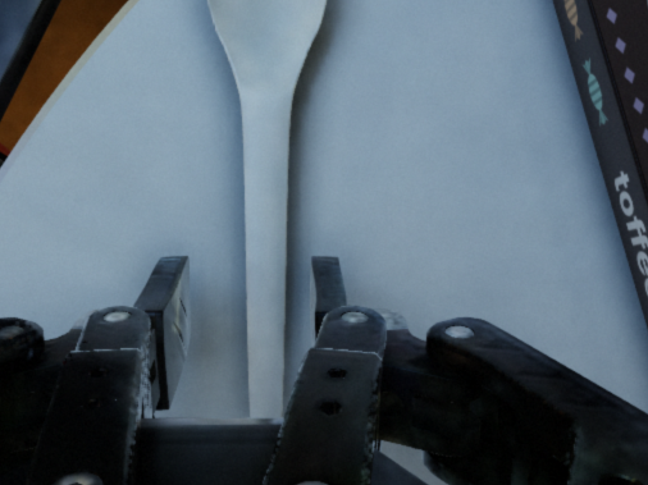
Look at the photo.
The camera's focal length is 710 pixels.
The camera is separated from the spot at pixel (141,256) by 192mm.
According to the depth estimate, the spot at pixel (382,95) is 199mm from the camera.
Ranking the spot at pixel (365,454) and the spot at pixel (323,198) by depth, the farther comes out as the spot at pixel (323,198).
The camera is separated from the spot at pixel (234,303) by 192mm.
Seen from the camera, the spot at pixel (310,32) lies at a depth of 191mm.
